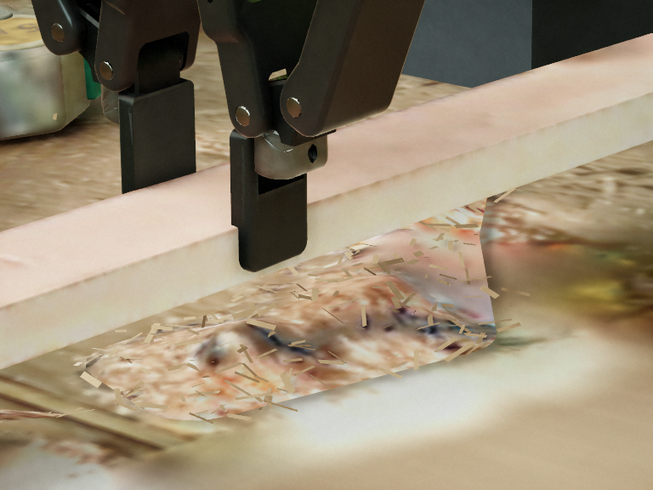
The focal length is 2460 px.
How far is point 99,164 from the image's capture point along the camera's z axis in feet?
2.748

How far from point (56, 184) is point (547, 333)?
0.652 feet

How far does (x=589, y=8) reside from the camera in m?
1.271

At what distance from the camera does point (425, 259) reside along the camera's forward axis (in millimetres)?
736

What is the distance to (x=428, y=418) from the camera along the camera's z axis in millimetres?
650

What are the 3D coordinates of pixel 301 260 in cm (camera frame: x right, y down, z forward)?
(-0.7, 0.4, 64.6)

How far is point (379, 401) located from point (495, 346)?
0.160 ft

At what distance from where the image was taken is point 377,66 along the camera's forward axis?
591 mm

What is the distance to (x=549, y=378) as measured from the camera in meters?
0.672

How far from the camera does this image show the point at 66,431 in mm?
644

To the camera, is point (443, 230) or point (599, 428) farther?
point (443, 230)

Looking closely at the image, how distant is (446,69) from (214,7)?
68.3 centimetres

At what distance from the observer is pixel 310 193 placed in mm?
650

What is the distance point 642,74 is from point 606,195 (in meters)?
0.057

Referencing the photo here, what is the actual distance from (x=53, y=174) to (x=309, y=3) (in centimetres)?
23.6

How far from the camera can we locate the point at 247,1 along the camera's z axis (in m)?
0.598

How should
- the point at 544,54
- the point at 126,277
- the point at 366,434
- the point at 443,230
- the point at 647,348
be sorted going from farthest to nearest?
the point at 544,54 > the point at 443,230 > the point at 647,348 > the point at 366,434 > the point at 126,277

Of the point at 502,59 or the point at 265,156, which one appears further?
the point at 502,59

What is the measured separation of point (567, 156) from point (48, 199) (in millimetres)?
183

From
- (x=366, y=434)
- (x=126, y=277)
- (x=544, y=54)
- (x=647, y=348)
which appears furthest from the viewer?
(x=544, y=54)

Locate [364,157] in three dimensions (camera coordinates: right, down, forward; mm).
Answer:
(10, -24, 679)

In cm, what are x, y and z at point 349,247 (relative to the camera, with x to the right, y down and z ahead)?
(0.7, 0.1, 74.7)

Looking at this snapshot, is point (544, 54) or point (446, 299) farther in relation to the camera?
point (544, 54)
